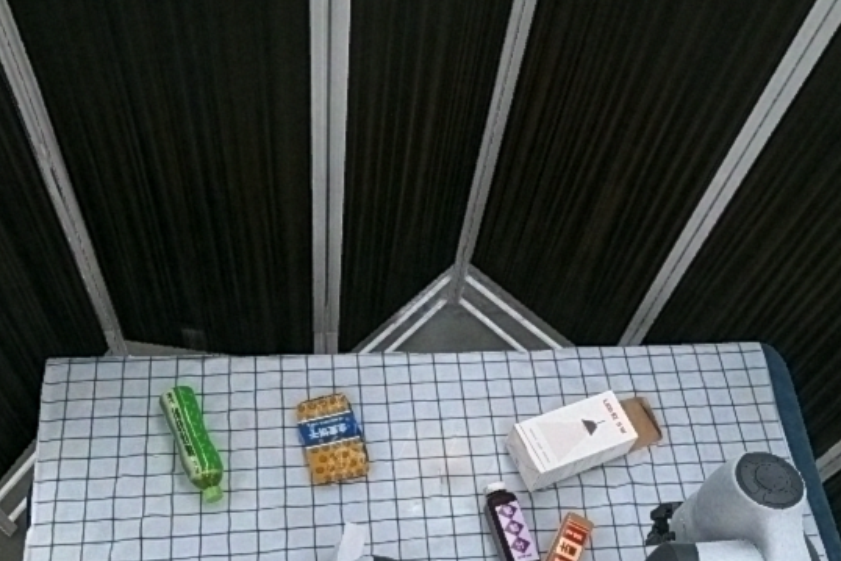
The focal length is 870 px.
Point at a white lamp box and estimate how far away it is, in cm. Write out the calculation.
Pixel: (621, 427)
Endpoints: (570, 404), (594, 465)
Size in pixels = √((594 − 570)² + (465 − 404)²) = 66 px
Real size ≈ 11.7 cm
Distance = focal length × real size / size in pixels = 870 × 11.7 / 66 = 154.2 cm
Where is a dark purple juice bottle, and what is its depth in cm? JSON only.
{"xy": [504, 530], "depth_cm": 144.5}
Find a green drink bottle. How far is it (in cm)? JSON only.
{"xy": [186, 421], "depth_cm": 146.9}
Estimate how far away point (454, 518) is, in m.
1.502
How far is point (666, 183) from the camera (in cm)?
171.3
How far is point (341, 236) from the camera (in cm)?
172.6
